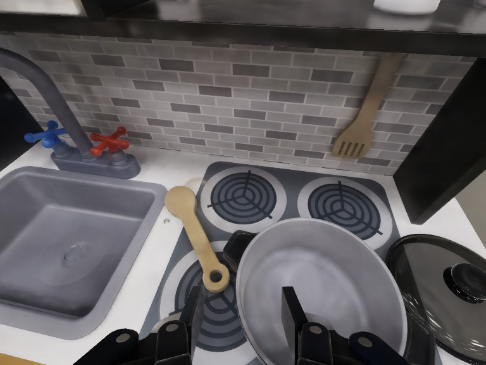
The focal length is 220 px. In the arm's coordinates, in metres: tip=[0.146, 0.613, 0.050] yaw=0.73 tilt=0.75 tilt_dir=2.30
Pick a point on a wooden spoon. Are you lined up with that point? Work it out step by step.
Wooden spoon: pixel (182, 206)
Where the gripper would land if lowered straight down: (243, 310)
Error right in the picture ≈ -0.077 m
Error up in the picture ≈ 0.125 m
Picture right, in the arm's axes = (cos(yaw), sin(yaw)) = (cos(0.73), sin(0.73)) = (0.745, 0.667)
Picture up, in the arm's axes = (-sin(yaw), cos(yaw)) = (-0.667, 0.745)
Move = error right · picture right + error up · picture up = -0.077 · (0.745, 0.667) + 0.125 · (-0.667, 0.745) = (-0.141, 0.042) m
Target = tip + move = (0.146, 0.613) + (-0.141, 0.042) = (0.005, 0.655) m
Length of the move = √((-0.141)² + 0.042²) = 0.147 m
Lined up (within 0.02 m)? 0.147 ≥ 0.02, so no
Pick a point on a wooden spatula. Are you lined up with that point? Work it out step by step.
Wooden spatula: pixel (352, 135)
Where the gripper would land if lowered straight down: (243, 310)
Error right in the picture ≈ 0.139 m
Error up in the picture ≈ 0.195 m
Picture right, in the arm's axes = (cos(yaw), sin(yaw)) = (cos(0.73), sin(0.73)) = (0.745, 0.667)
Picture up, in the arm's axes = (-sin(yaw), cos(yaw)) = (-0.667, 0.745)
Move = error right · picture right + error up · picture up = 0.139 · (0.745, 0.667) + 0.195 · (-0.667, 0.745) = (-0.027, 0.238) m
Target = tip + move = (0.146, 0.613) + (-0.027, 0.238) = (0.119, 0.851) m
Length of the move = √((-0.027)² + 0.238²) = 0.240 m
Lined up (within 0.02 m)? 0.240 ≥ 0.02, so no
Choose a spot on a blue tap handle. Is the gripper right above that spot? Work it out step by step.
Blue tap handle: pixel (50, 134)
Where the gripper would land if lowered straight down: (243, 310)
Error right in the picture ≈ -0.262 m
Error up in the picture ≈ 0.211 m
Picture right, in the arm's axes = (cos(yaw), sin(yaw)) = (cos(0.73), sin(0.73)) = (0.745, 0.667)
Picture up, in the arm's axes = (-sin(yaw), cos(yaw)) = (-0.667, 0.745)
Move = error right · picture right + error up · picture up = -0.262 · (0.745, 0.667) + 0.211 · (-0.667, 0.745) = (-0.336, -0.018) m
Target = tip + move = (0.146, 0.613) + (-0.336, -0.018) = (-0.190, 0.595) m
Length of the move = √((-0.336)² + (-0.018)²) = 0.336 m
Lined up (within 0.02 m)? 0.336 ≥ 0.02, so no
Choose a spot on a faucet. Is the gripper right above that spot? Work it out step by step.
Faucet: pixel (57, 103)
Where the gripper would land if lowered straight down: (243, 310)
Error right in the picture ≈ -0.217 m
Error up in the picture ≈ 0.201 m
Picture right, in the arm's axes = (cos(yaw), sin(yaw)) = (cos(0.73), sin(0.73)) = (0.745, 0.667)
Picture up, in the arm's axes = (-sin(yaw), cos(yaw)) = (-0.667, 0.745)
Move = error right · picture right + error up · picture up = -0.217 · (0.745, 0.667) + 0.201 · (-0.667, 0.745) = (-0.296, 0.005) m
Target = tip + move = (0.146, 0.613) + (-0.296, 0.005) = (-0.150, 0.618) m
Length of the move = √((-0.296)² + 0.005²) = 0.296 m
Lined up (within 0.02 m)? 0.296 ≥ 0.02, so no
